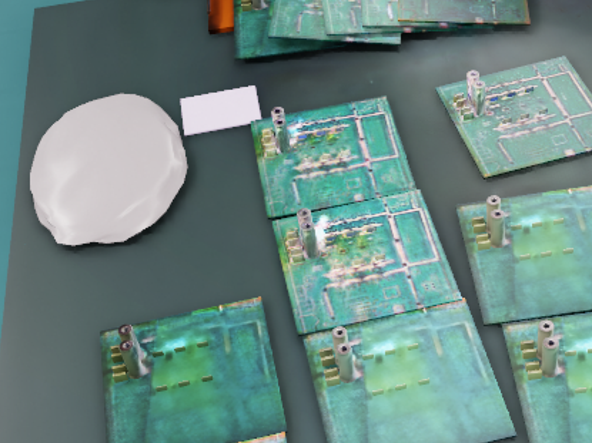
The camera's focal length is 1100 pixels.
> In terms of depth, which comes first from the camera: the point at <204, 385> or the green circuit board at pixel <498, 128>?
The point at <204, 385> is closer to the camera.
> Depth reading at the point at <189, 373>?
That's 78.2 cm.
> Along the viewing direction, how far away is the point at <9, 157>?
100.0 cm from the camera.
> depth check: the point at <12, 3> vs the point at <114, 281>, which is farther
The point at <12, 3> is the farther one.
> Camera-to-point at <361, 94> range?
About 99.5 cm.
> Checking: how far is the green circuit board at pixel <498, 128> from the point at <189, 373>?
About 34.3 cm, straight-line.
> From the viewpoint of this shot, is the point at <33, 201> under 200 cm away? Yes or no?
yes
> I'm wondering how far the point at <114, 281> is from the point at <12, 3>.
It comes to 44.5 cm.
